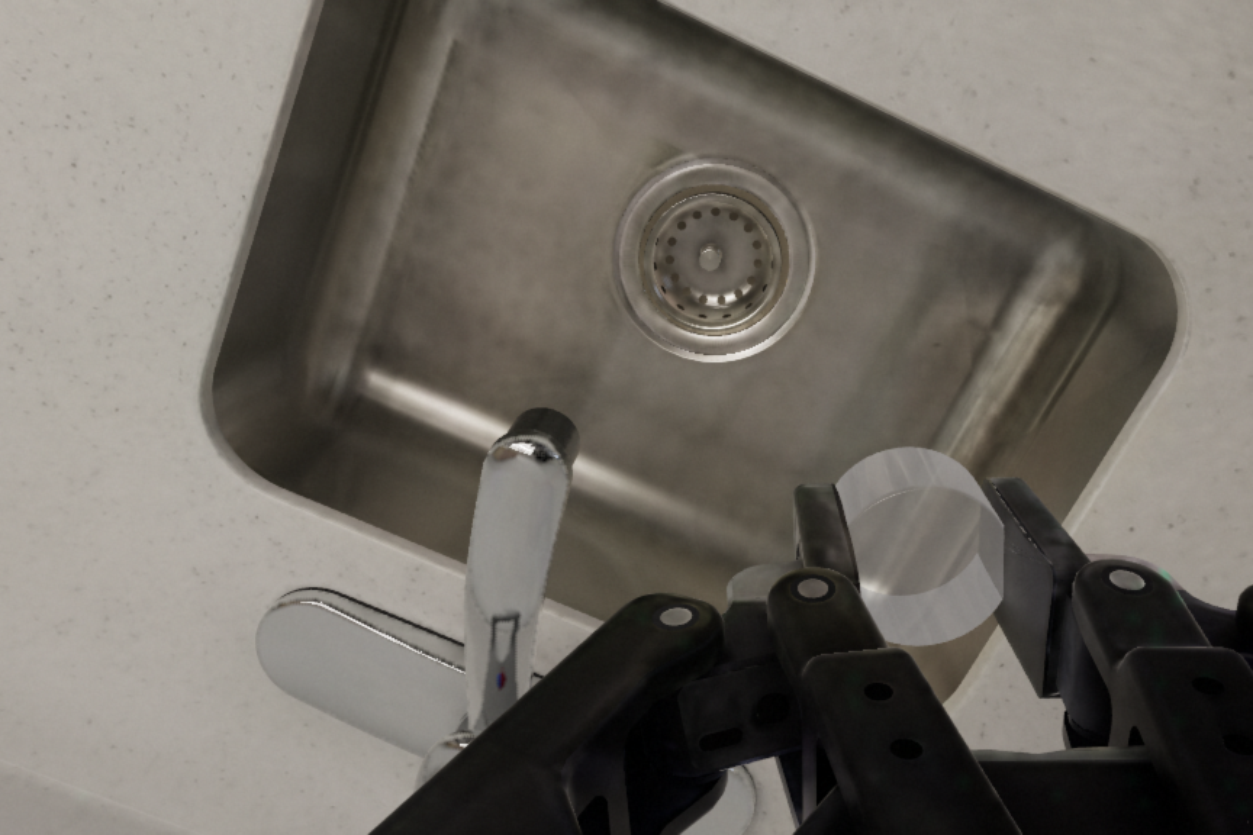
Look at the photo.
1. Across, is the metal sink drain strainer bigger than 16 cm?
no
2. Could you check which is nearer to the camera, the chrome tap located at x=525, y=522 or the tap plate located at x=309, y=628?
chrome tap
3. How far is the metal sink drain strainer from where the picture was taken in cm? No need to be exact. Number only.
55
4. Can you measure the tap plate located at x=309, y=628 to the metal sink drain strainer located at x=708, y=248 in cm? No need to be exact. Number only.
29
